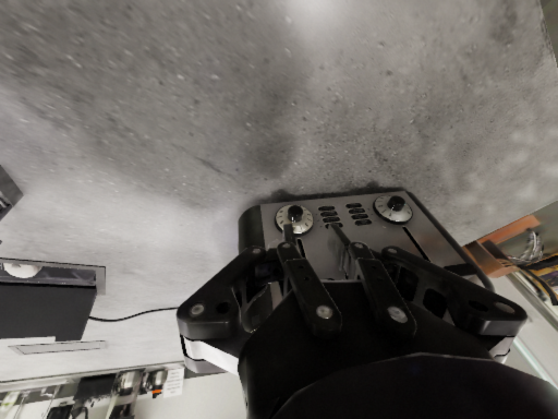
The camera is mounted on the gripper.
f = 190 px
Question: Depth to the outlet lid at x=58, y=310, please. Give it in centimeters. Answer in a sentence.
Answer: From the lens, the outlet lid at x=58, y=310 is about 37.9 cm away.

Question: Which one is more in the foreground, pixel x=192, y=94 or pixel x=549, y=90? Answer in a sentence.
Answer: Looking at pixel x=192, y=94 and pixel x=549, y=90, what sits nearer the lens is pixel x=192, y=94.

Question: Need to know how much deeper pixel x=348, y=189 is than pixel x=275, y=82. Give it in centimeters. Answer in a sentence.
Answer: The additional distance from the camera to pixel x=348, y=189, beyond pixel x=275, y=82, is 12.1 cm.

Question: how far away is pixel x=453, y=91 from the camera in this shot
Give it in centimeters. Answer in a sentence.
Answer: The range from the camera to pixel x=453, y=91 is 20.9 cm.

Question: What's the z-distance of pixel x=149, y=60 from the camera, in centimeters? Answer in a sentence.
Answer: The z-distance from the camera to pixel x=149, y=60 is 15.3 cm.

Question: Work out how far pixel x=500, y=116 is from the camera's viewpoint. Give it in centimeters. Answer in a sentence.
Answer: Pixel x=500, y=116 appears at a camera distance of 24.3 cm.

